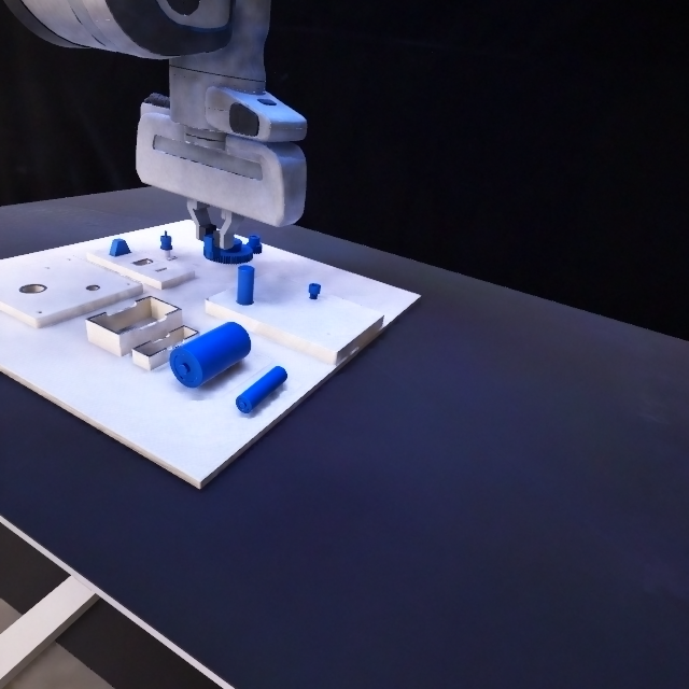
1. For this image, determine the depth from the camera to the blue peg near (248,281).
I'd estimate 44.9 cm.
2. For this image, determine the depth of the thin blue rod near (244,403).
I'd estimate 33.4 cm.
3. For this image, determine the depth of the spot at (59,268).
I'd estimate 48.4 cm.
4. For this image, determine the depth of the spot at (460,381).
I'd estimate 43.1 cm.
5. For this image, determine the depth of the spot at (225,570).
I'd estimate 23.8 cm.
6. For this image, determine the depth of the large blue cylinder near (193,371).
I'd estimate 34.6 cm.
